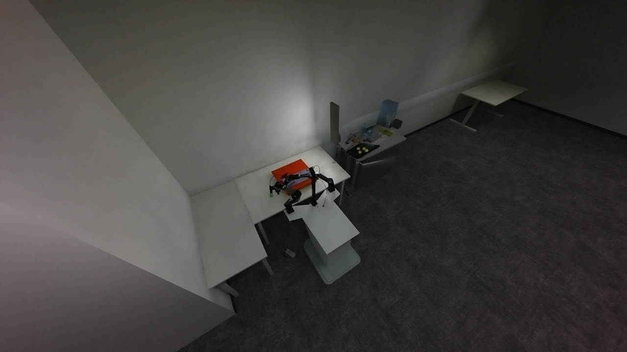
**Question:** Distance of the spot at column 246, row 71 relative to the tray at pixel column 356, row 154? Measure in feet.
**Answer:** 6.0 feet

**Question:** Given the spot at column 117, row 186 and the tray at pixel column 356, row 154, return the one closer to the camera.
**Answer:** the spot at column 117, row 186

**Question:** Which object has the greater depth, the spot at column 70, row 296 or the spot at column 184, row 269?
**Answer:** the spot at column 184, row 269

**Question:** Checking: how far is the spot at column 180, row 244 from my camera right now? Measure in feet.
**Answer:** 5.1 feet

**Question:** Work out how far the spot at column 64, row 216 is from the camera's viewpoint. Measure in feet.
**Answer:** 2.3 feet

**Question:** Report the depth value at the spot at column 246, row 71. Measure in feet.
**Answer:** 6.0 feet

